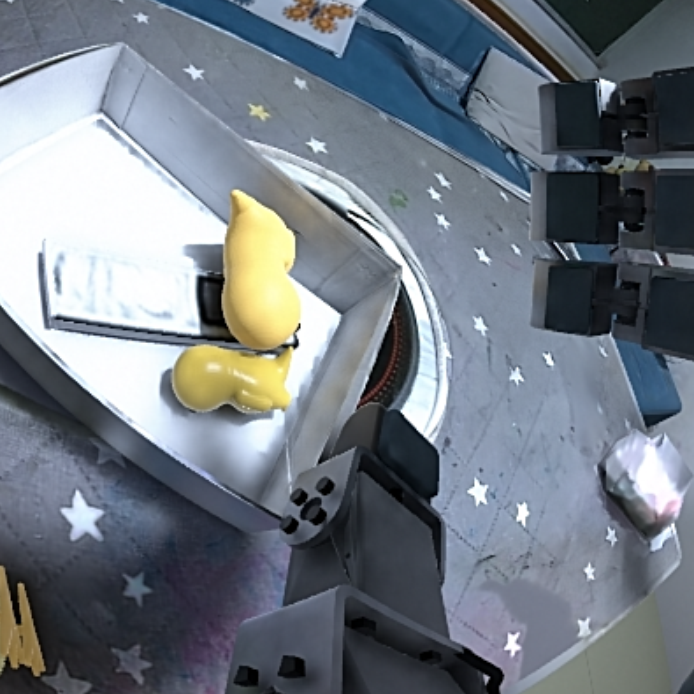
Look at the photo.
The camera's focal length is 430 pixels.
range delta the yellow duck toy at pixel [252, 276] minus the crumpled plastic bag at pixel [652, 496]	-15 cm
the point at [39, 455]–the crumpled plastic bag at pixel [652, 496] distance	54 cm
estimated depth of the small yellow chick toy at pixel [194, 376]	22 cm
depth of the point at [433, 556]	9 cm
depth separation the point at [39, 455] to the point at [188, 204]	11 cm
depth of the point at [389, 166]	48 cm
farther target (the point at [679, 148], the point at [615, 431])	the point at [615, 431]
